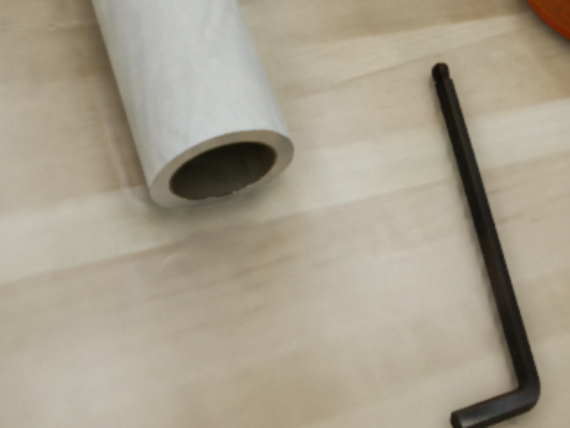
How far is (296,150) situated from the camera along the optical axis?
330 millimetres

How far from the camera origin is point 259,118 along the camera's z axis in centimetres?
27.4

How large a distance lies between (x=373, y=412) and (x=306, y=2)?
0.622 feet

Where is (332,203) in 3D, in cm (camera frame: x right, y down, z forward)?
(2.0, -0.4, 32.2)

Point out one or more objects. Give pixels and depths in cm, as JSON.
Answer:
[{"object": "black hex key", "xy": [517, 341], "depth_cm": 30.1}]

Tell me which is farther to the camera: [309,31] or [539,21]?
[539,21]

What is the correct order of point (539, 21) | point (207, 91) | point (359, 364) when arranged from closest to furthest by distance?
point (207, 91) < point (359, 364) < point (539, 21)

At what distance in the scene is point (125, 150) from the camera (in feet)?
1.036

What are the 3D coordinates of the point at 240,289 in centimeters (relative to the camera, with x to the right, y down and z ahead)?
(-1.6, 2.8, 29.9)

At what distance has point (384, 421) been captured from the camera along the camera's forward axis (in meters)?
0.286

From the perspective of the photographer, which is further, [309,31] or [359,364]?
[309,31]

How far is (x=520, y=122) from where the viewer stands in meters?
0.360

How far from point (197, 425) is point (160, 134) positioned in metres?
0.099

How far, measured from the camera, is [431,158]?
342 millimetres

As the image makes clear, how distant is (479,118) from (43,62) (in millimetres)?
189

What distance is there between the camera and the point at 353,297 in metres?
0.306

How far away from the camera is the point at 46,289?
286mm

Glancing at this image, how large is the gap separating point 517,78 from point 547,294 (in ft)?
0.362
